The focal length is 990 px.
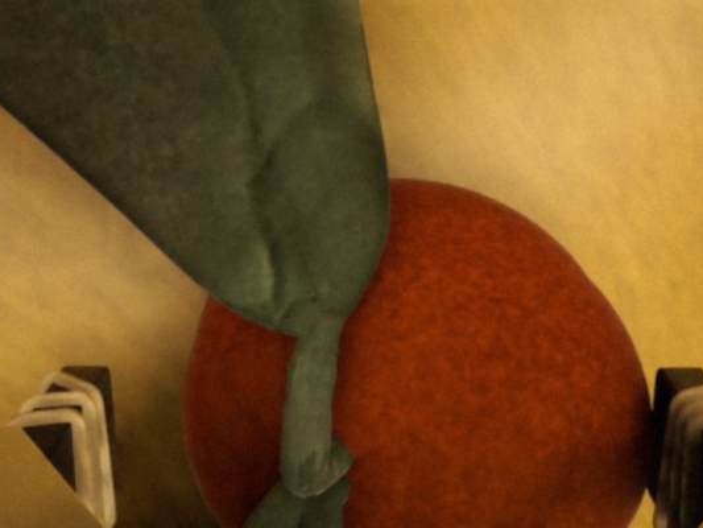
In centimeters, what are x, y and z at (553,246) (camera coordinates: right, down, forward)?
(3.1, -0.3, 15.4)

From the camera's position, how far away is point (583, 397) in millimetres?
139

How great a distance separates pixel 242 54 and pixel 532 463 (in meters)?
0.07

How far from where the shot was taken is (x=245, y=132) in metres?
0.12

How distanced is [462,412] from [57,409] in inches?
2.16

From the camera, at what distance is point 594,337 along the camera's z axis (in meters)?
0.14

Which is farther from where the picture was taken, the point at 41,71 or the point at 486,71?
the point at 486,71

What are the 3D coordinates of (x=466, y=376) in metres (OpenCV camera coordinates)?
(0.016, 0.015, 0.135)

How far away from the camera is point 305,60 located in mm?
123

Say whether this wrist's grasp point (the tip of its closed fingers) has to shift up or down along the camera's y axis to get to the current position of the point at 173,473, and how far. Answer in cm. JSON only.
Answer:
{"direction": "down", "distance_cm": 2.3}

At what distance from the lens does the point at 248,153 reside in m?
0.12

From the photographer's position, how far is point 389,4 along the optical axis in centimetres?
17.1

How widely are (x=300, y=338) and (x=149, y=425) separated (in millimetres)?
90

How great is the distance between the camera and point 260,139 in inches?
4.79

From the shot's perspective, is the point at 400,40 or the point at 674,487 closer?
the point at 674,487

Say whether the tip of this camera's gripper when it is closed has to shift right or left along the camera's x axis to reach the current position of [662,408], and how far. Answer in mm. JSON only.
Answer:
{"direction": "right", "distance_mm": 41}

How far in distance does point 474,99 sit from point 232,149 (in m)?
0.08

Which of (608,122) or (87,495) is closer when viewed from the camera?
(87,495)

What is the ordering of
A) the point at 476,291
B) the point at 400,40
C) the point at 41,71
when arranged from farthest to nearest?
the point at 400,40 → the point at 476,291 → the point at 41,71

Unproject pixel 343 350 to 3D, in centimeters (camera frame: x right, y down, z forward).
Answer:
(-0.1, 1.2, 13.8)

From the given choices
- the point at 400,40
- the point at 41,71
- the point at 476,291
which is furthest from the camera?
the point at 400,40

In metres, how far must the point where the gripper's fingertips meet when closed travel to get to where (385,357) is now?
0.03

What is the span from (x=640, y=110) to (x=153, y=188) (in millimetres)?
112

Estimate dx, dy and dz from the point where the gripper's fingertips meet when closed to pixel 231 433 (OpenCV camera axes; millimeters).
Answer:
(-24, 3, -21)

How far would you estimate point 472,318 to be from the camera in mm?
137

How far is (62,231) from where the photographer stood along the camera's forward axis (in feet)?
0.58
